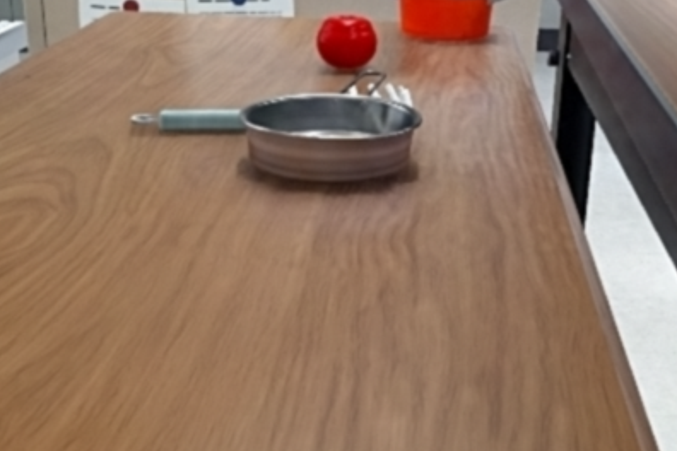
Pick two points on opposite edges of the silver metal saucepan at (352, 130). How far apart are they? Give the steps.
Physical size ≈ 9.7 cm
Edge pixels: (250, 159), (419, 112)
Size in pixels = √((419 − 250)² + (159 − 112)²) = 175 px
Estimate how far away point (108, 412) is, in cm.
31.9
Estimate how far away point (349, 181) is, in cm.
52.3
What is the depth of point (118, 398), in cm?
32.7
